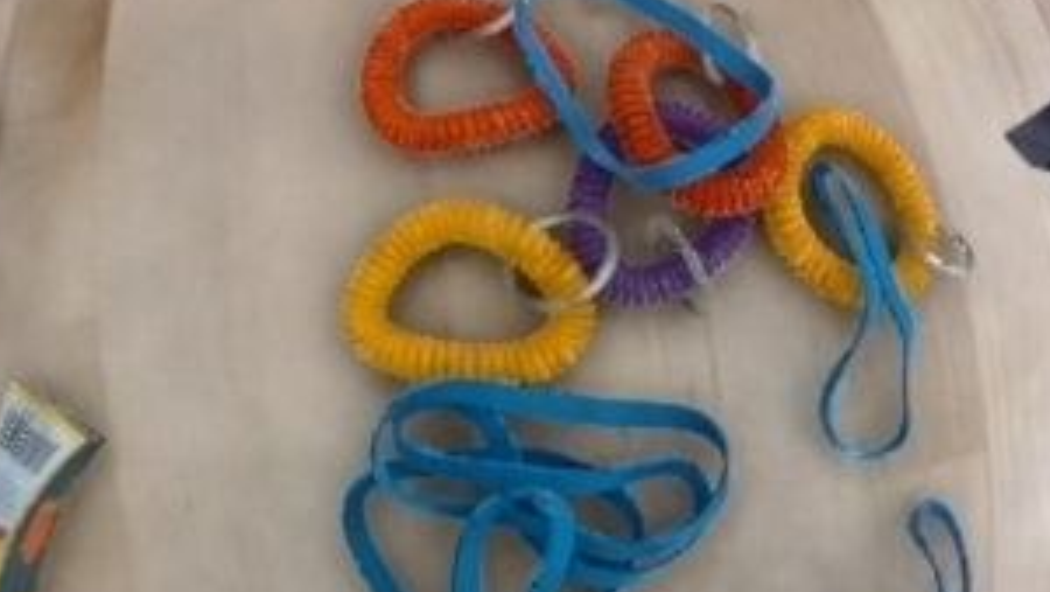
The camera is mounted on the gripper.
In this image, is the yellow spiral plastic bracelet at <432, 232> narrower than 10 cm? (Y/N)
Y.
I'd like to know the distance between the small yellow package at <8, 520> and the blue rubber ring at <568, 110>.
About 16.5 cm.
